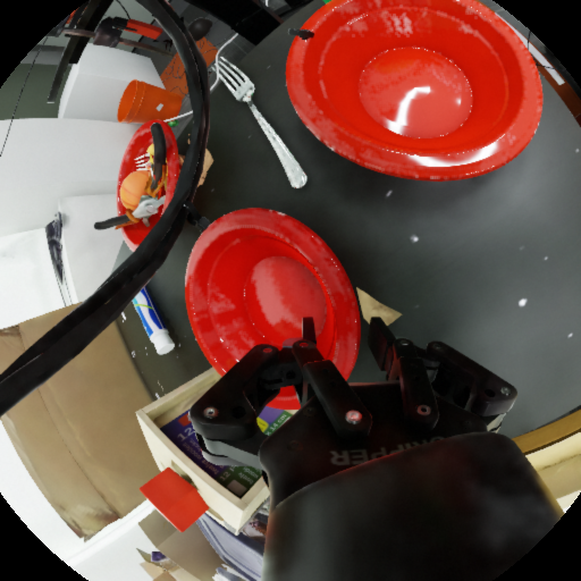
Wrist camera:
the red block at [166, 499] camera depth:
15cm.
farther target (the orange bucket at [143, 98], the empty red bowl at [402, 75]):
The orange bucket.
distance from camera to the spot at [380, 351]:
14cm.
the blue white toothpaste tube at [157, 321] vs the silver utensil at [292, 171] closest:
The silver utensil.
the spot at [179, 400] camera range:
23cm.
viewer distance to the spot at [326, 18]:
10cm.
